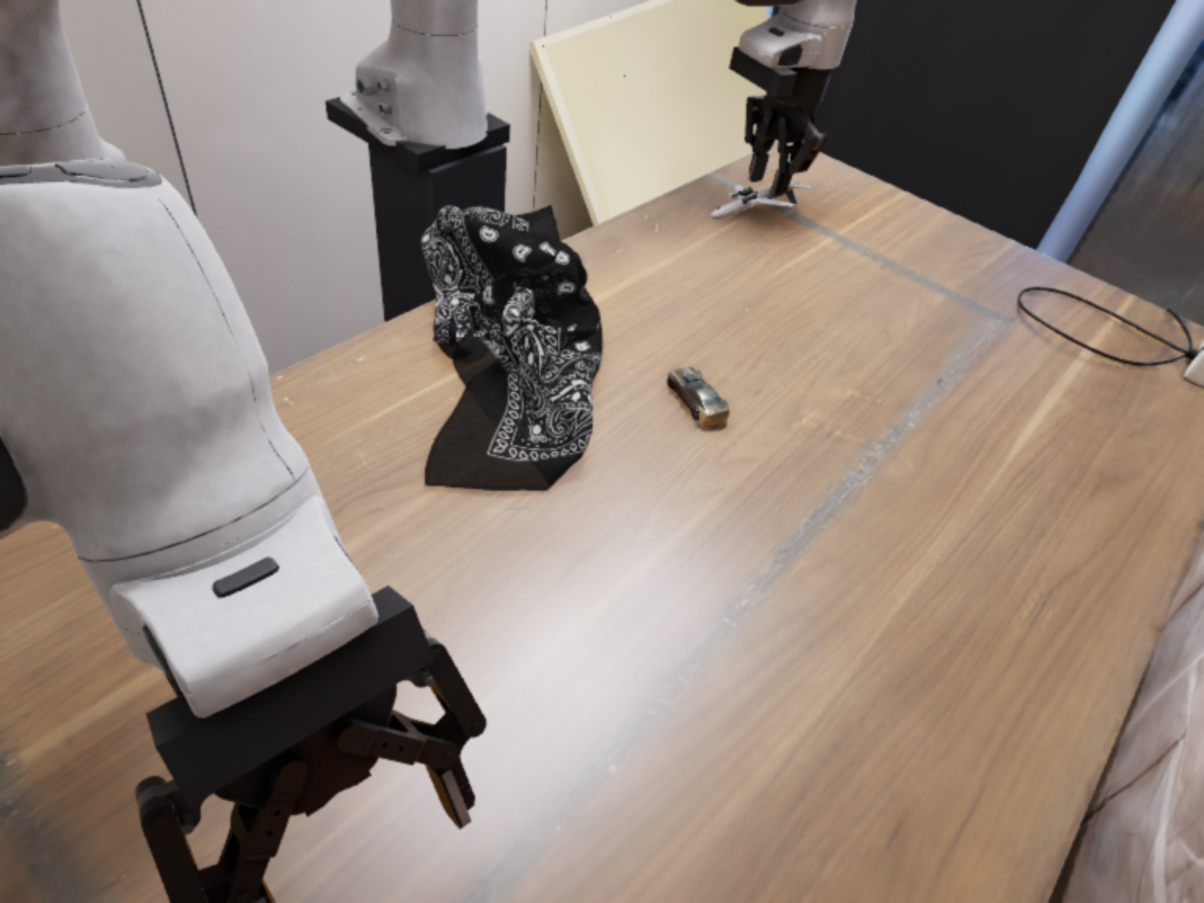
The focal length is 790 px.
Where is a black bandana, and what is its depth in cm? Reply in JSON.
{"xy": [497, 438], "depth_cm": 73.0}
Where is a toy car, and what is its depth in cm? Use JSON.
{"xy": [693, 388], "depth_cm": 78.6}
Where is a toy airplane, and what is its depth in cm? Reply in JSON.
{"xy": [743, 203], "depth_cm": 107.4}
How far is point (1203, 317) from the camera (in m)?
2.07
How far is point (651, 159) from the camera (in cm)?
209.5
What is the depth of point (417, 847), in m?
0.48
